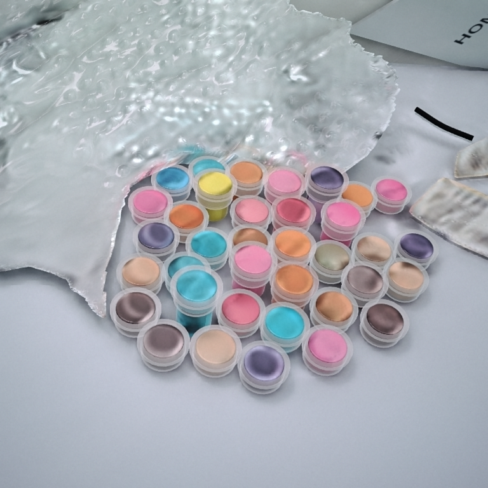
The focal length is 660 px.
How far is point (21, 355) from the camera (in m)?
0.315
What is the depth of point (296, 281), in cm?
33.4
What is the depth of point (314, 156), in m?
0.403
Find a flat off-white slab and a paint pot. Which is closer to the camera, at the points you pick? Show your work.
Flat off-white slab: at (460, 204), depth ≈ 41.5 cm
Paint pot: at (212, 359), depth ≈ 31.0 cm
Comparison: 31.0 < 41.5
Closer: paint pot
